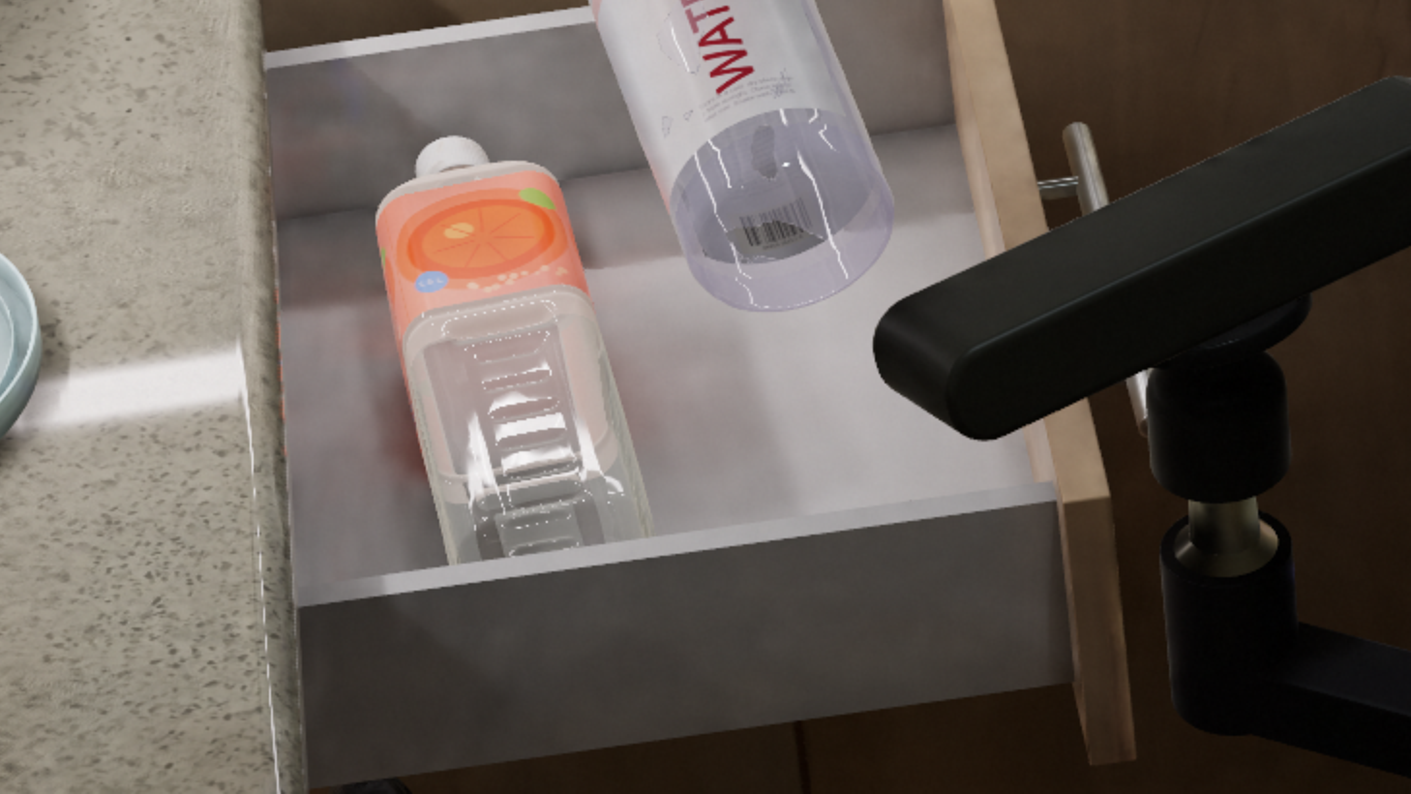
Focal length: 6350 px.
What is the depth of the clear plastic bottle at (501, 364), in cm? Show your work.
Physical size: about 8.0 cm
Endpoints: (406, 388), (601, 339)
Size in pixels = sqrt((601 - 406)^2 + (388 - 339)^2) = 201 px
Distance from the camera = focal length * physical size / size in pixels = 6350 * 8.0 / 201 = 252.7 cm
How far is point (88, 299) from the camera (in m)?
2.454
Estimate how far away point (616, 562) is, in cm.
235.6
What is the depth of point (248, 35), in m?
2.597
